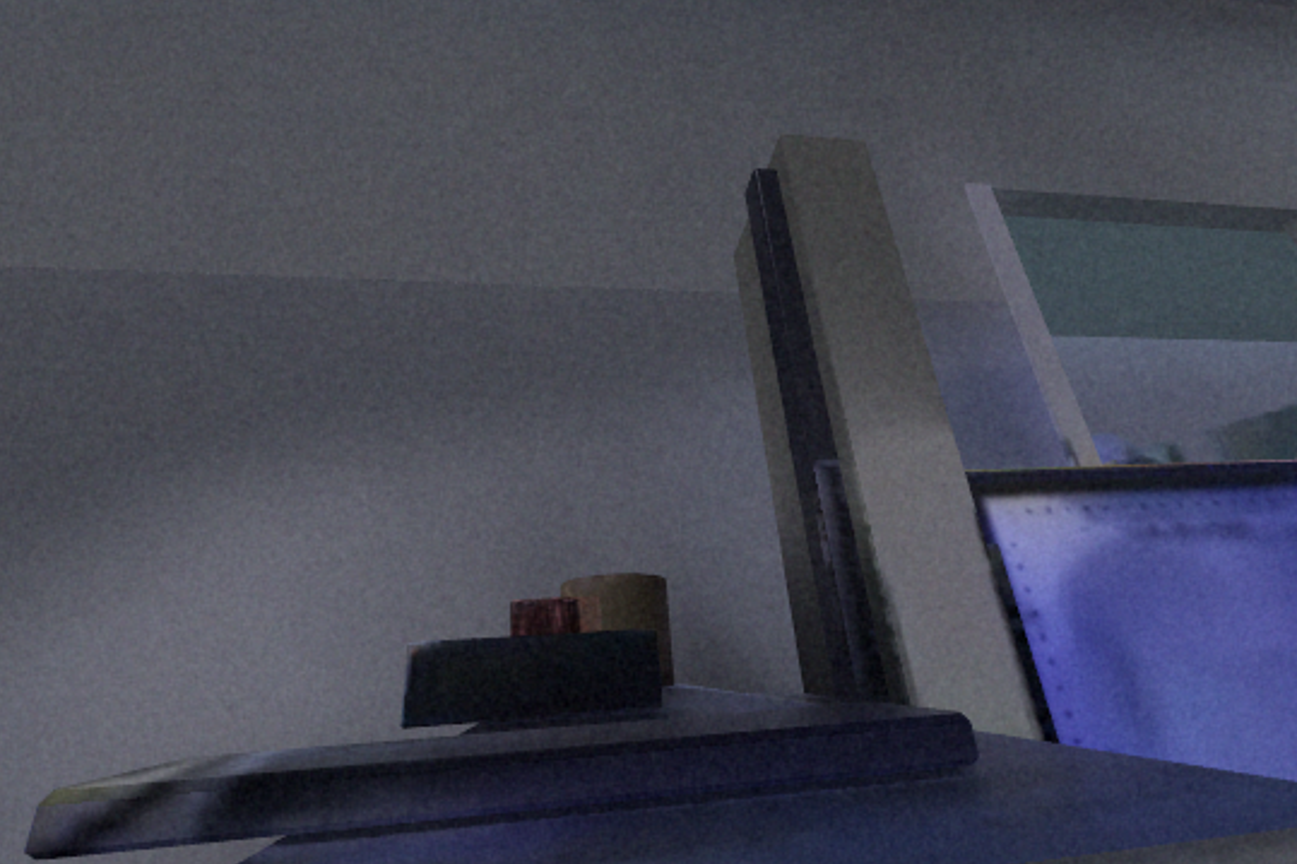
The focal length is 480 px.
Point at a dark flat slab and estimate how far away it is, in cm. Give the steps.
Position in the image: (400, 778)
Edge pixels: (33, 817), (969, 721)
Size in pixels = √((969 − 33)² + (817 − 721)²) = 941 px
Actual size ≈ 11.9 cm
Depth = focal length × actual size / size in pixels = 480 × 11.9 / 941 = 6.1 cm
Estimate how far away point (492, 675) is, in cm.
17.9
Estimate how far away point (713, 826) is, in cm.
5.4
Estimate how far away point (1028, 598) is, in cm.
27.1
